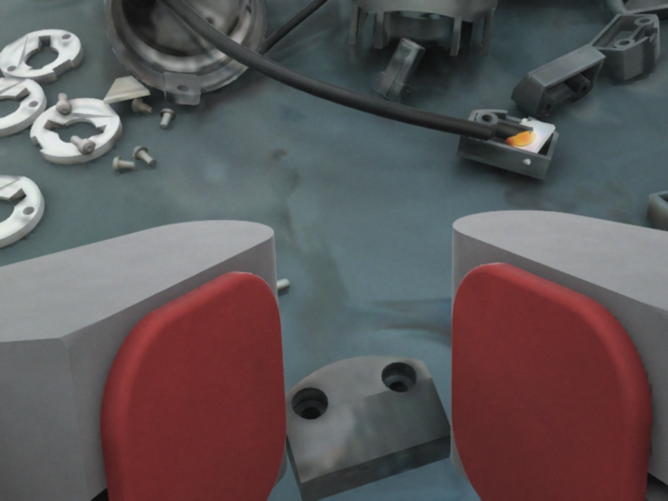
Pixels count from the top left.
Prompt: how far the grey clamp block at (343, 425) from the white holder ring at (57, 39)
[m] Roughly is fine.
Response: That's roughly 0.18 m.

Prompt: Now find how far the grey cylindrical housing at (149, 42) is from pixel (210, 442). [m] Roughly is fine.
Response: Around 0.17 m.

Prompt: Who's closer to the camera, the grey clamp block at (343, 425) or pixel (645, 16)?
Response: That would be the grey clamp block at (343, 425).

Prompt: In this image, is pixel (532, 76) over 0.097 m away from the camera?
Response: yes

